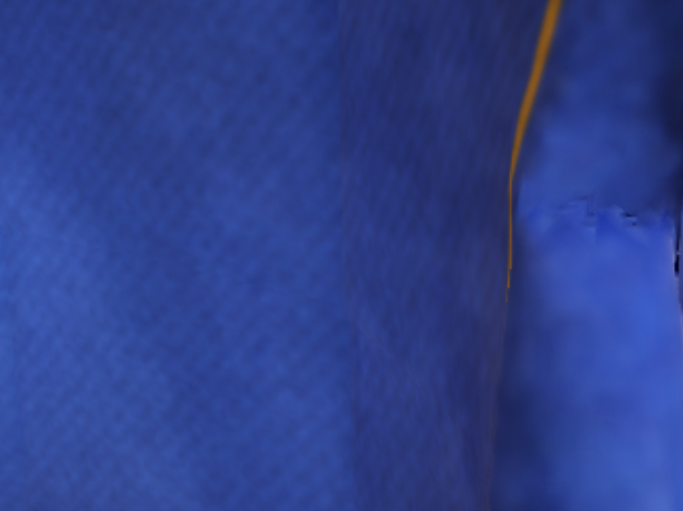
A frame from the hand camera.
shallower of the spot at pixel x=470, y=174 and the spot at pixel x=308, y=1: The spot at pixel x=470, y=174.
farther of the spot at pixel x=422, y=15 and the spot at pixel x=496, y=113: The spot at pixel x=422, y=15.
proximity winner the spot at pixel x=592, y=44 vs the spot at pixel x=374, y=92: The spot at pixel x=592, y=44.
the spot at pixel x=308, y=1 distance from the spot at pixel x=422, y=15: 1.3 inches.
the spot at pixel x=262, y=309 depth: 6.1 inches.
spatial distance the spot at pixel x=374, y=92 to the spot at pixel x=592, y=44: 2.2 inches.
